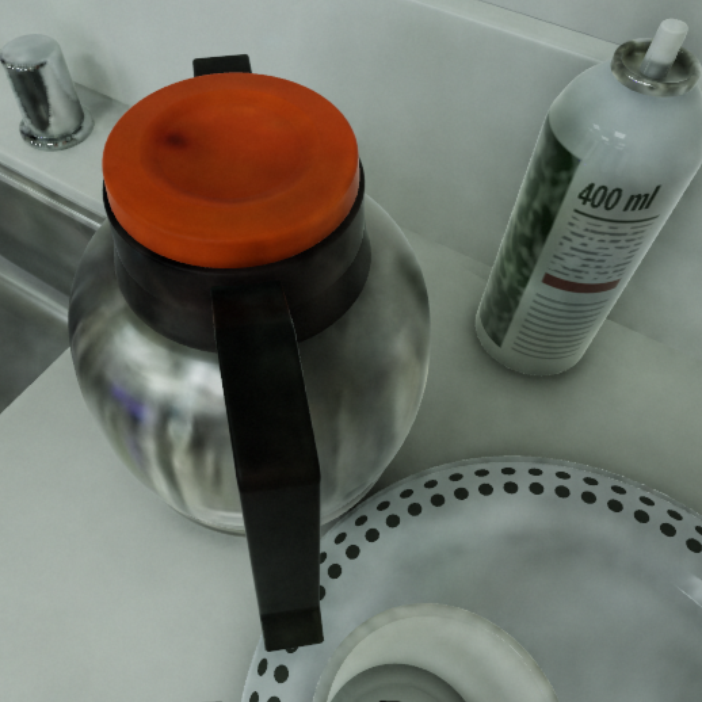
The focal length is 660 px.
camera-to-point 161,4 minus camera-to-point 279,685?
0.161 m
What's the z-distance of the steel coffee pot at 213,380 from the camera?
0.234 m
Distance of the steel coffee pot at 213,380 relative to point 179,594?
0.139 m
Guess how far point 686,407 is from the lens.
0.393 m
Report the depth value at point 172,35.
0.445 m
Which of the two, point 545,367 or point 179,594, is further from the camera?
point 545,367
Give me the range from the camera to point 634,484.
0.334 m
